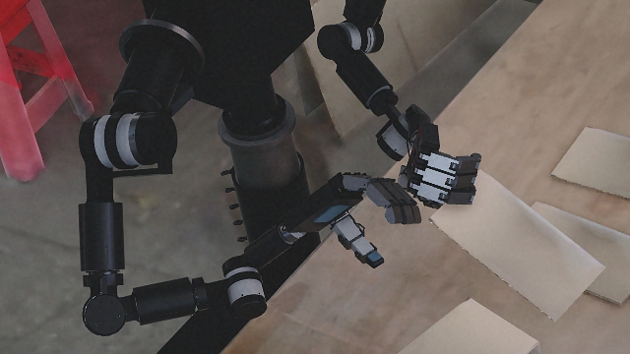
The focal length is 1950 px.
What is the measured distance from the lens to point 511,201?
3.801 m

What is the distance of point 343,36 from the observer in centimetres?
408.8

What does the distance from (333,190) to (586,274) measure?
0.557 m

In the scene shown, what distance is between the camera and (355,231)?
11.953 ft

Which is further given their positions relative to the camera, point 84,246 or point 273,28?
point 273,28

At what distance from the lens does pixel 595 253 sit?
3979 millimetres

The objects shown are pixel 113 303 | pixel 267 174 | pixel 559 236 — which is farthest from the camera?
pixel 267 174

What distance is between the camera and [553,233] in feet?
12.393

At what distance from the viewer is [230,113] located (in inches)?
158.08

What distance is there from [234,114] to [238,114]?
0.013 meters

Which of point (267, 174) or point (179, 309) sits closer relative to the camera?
point (179, 309)

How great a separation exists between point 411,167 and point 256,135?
386 millimetres

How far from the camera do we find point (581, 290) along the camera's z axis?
12.183 feet

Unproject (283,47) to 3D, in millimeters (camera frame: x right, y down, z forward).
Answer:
(-62, -260, 3911)

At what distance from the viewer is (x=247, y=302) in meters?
3.618

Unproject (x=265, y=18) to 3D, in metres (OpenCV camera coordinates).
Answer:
(-0.098, -0.313, 3.827)

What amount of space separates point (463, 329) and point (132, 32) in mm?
835
